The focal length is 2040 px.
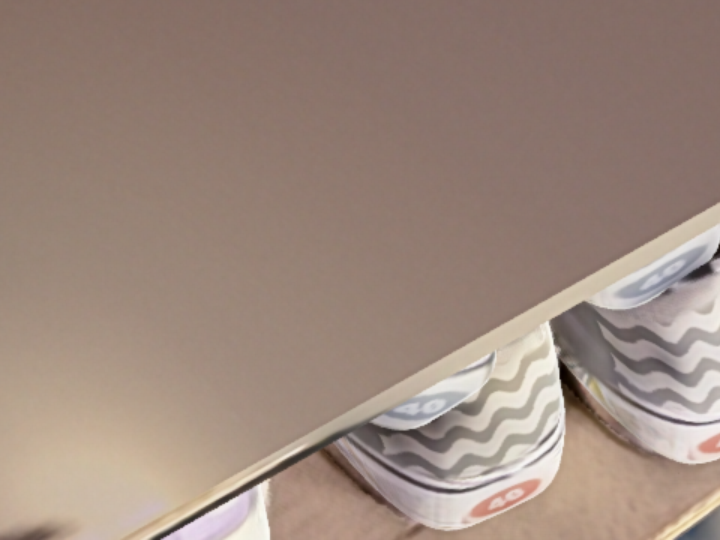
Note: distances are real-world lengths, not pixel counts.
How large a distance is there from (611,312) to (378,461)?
91 mm

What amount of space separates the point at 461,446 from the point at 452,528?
4.4cm

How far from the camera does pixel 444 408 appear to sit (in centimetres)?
61.8

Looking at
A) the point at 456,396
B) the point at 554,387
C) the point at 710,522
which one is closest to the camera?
the point at 456,396

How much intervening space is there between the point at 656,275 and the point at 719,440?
0.079 metres

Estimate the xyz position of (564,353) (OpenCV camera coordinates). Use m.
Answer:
(0.072, 0.029, 0.717)

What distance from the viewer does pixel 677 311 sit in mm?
653

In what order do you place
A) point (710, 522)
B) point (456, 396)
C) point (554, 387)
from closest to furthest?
point (456, 396) → point (554, 387) → point (710, 522)

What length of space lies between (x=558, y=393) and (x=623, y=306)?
0.125 ft

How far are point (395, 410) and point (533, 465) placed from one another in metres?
0.082

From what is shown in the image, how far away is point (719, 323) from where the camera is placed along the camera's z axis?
658mm

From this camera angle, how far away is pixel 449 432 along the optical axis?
2.121 feet

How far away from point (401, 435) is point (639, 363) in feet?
0.276

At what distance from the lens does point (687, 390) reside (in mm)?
669

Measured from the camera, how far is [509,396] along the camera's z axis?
0.645 m

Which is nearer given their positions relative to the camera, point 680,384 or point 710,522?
point 680,384

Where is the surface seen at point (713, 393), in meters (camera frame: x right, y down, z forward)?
(0.116, 0.041, 0.670)

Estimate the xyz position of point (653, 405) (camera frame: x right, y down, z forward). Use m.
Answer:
(0.098, 0.045, 0.683)

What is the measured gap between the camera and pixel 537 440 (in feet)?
2.180

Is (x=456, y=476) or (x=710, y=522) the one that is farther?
(x=710, y=522)

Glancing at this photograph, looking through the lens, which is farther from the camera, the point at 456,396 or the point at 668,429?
the point at 668,429

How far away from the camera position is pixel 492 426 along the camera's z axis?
0.649 metres

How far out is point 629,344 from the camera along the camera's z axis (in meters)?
0.674
